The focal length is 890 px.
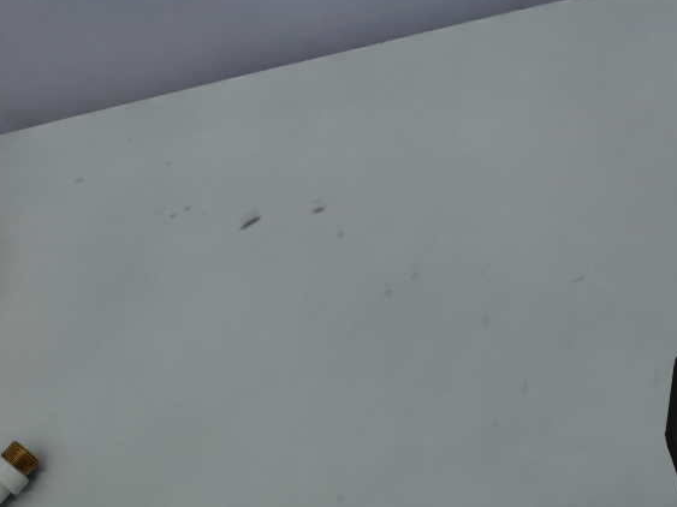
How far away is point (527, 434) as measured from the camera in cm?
43.4

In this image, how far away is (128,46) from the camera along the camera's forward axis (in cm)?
78.0

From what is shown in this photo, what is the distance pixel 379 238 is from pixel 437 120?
0.378 feet

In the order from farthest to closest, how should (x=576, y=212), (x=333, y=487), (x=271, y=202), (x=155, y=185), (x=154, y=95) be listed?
(x=154, y=95) > (x=155, y=185) > (x=271, y=202) > (x=576, y=212) > (x=333, y=487)

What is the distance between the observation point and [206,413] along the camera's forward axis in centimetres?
51.6

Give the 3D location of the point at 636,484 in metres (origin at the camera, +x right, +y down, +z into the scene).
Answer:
(0.134, 0.104, 0.397)

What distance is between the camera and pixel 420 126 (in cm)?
63.5

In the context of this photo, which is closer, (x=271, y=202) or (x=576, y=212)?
(x=576, y=212)

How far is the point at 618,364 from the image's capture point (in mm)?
443

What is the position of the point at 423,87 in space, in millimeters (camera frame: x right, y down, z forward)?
(64, -125, 667)

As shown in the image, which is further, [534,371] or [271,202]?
[271,202]

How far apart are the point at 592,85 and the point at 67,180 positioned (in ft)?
1.419

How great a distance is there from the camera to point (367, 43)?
2.460 feet

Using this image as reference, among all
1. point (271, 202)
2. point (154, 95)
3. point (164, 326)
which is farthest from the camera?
point (154, 95)

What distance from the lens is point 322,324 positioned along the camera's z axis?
533 mm

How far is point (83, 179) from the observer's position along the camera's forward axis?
0.746m

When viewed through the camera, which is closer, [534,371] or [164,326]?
[534,371]

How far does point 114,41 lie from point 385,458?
48.9 cm

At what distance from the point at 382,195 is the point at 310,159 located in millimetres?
82

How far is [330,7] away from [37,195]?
0.960ft

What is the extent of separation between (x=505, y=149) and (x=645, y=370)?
201mm

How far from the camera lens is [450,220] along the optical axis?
0.557m

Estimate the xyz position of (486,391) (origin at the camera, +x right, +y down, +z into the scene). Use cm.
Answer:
(7.7, 7.2, 45.9)
